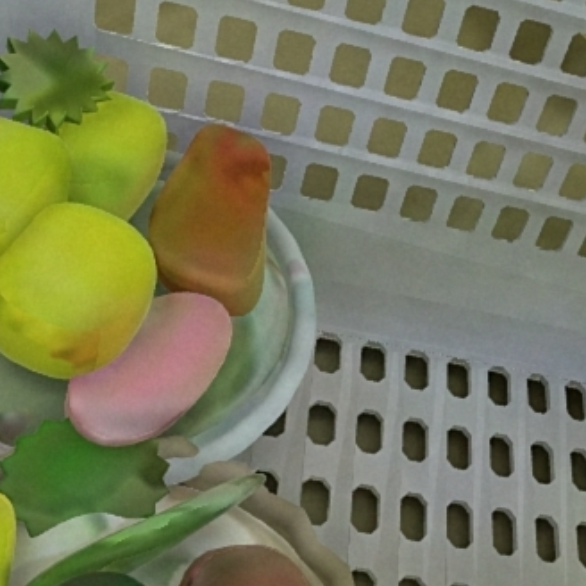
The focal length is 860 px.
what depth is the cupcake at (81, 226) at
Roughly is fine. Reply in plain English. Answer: I'd estimate 5 inches.
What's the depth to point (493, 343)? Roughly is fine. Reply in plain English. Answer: It's roughly 8 inches from the lens.
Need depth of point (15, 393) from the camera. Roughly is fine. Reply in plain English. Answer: The depth is 5 inches.
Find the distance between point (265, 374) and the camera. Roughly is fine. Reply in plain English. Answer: 5 inches, roughly.
